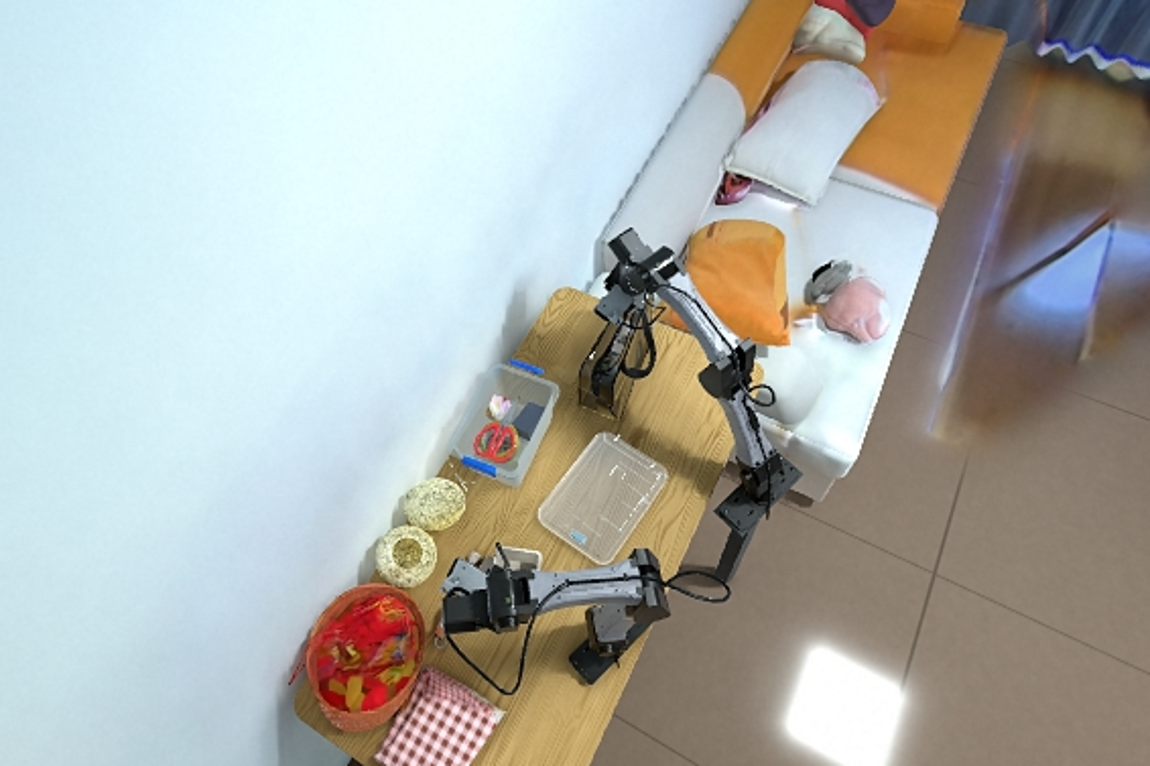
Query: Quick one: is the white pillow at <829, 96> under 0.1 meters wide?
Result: No
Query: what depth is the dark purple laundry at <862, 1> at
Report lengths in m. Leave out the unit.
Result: 2.82
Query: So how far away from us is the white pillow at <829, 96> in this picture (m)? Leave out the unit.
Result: 2.71
